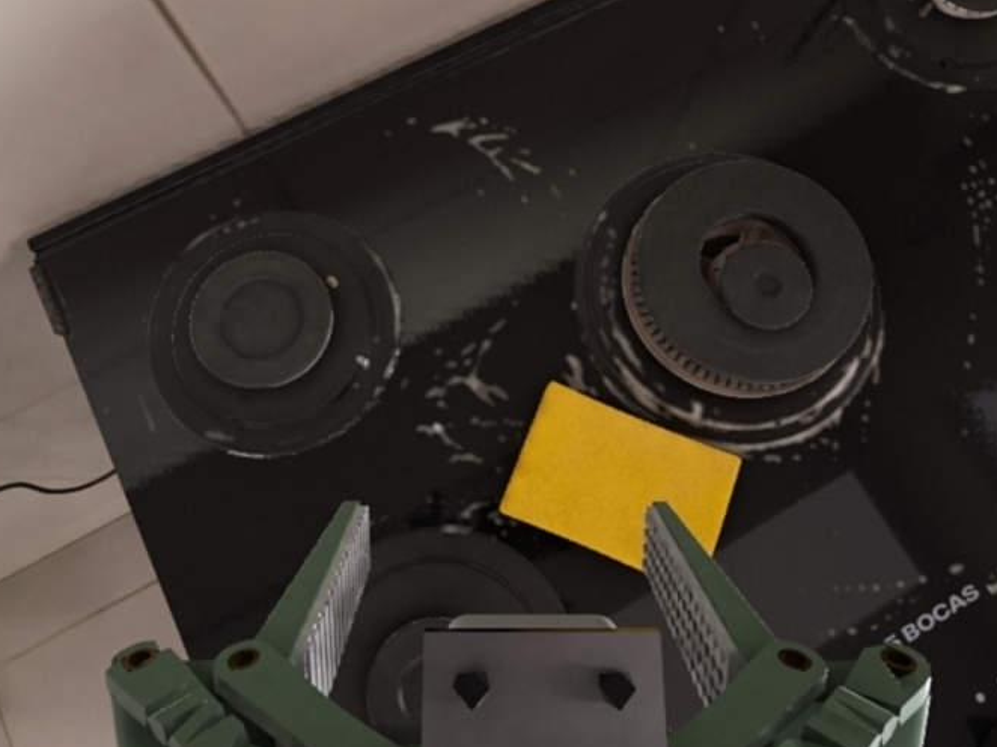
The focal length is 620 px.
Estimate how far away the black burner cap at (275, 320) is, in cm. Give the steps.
Physical size ≈ 8.3 cm
Edges: (189, 320), (330, 320)
Size in the image = 330 - 189 = 141 px
Distance = focal length * physical size / size in the image = 620 * 8.3 / 141 = 36.5 cm
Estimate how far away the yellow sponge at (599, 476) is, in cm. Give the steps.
Physical size ≈ 11.8 cm
Edges: (524, 446), (721, 526)
Size in the image = sqrt((721 - 524)^2 + (526 - 446)^2) = 213 px
Distance = focal length * physical size / size in the image = 620 * 11.8 / 213 = 34.3 cm
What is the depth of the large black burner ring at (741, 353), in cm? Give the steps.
Physical size ≈ 13.9 cm
Edges: (637, 272), (871, 272)
Size in the image = 871 - 637 = 234 px
Distance = focal length * physical size / size in the image = 620 * 13.9 / 234 = 36.8 cm
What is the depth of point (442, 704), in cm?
6.9
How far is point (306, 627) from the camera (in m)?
0.138
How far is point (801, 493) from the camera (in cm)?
37.2
